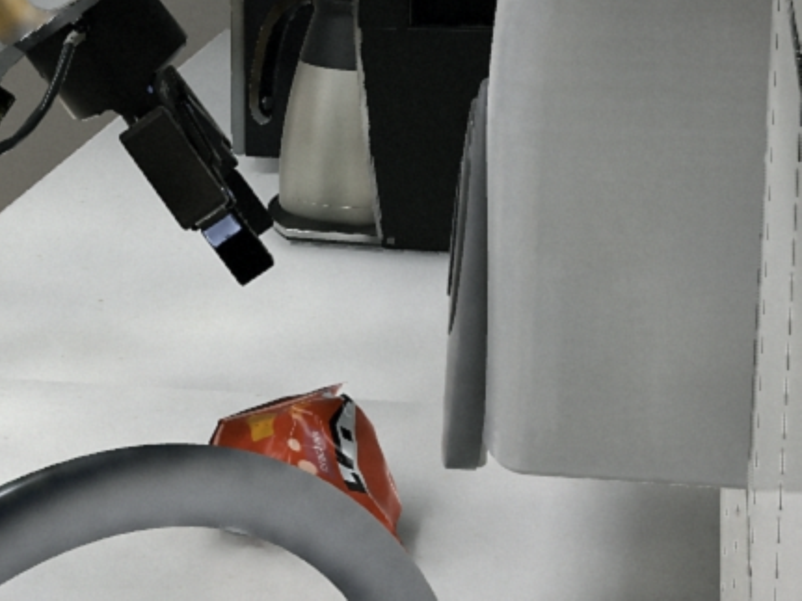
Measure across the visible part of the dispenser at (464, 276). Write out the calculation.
Real size: about 12.3 cm
Edges: (464, 470), (465, 133)
Size in pixels = sqrt((465 - 464)^2 + (470 - 133)^2) = 337 px
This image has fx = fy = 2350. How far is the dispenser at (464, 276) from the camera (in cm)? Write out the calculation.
Depth = focal length * real size / size in pixels = 2350 * 12.3 / 337 = 85.8 cm
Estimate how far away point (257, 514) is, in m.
0.500
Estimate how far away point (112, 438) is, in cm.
150.1
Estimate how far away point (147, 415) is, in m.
1.543
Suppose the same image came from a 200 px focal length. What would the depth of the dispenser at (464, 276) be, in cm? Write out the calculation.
Depth = focal length * real size / size in pixels = 200 * 12.3 / 337 = 7.3 cm
